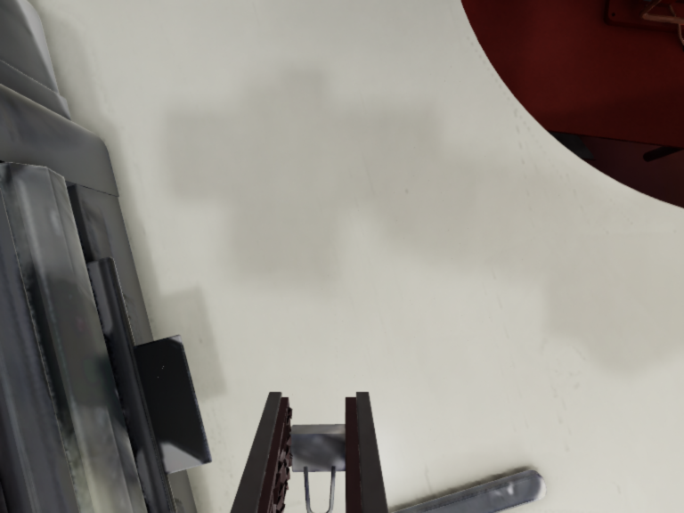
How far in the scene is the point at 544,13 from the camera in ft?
2.661

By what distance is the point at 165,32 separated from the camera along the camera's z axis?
0.330 meters

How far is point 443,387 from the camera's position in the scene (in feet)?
1.052

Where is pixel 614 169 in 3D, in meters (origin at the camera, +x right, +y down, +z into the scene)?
(0.630, -0.200, 1.065)

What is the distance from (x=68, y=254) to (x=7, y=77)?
0.123 m

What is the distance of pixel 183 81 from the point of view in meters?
0.329

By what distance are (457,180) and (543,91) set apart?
0.603 meters

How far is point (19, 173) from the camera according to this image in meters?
0.218

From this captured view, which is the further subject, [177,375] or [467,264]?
[467,264]

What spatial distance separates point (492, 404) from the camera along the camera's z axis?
320mm

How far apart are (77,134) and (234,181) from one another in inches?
3.94

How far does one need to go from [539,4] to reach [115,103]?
30.60 inches

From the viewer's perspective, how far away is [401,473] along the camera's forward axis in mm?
320

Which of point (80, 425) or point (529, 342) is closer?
point (80, 425)

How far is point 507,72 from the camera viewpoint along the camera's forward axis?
81.0 cm

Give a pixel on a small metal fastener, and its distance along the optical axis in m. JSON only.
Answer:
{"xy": [309, 441], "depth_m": 0.125}

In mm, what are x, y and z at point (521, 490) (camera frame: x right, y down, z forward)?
(120, 156, 309)

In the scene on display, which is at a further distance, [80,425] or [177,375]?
[177,375]
